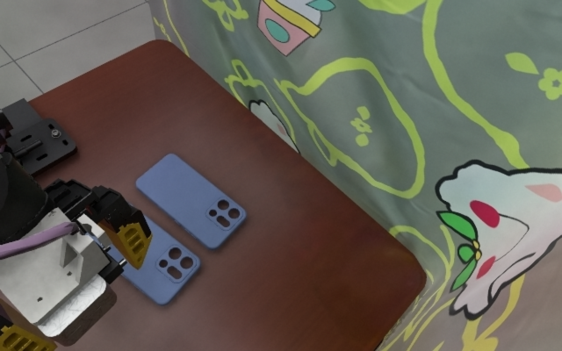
1. please estimate depth for pixel column 265, row 139
Give it in millimeters. Just the number.
648
2. Looking at this photo, what's the depth of pixel column 53, row 330? Give it in millimeters. Just the number.
237
3. camera to pixel column 17, row 264 distance pls
Give it in millimeters. Just the number.
252
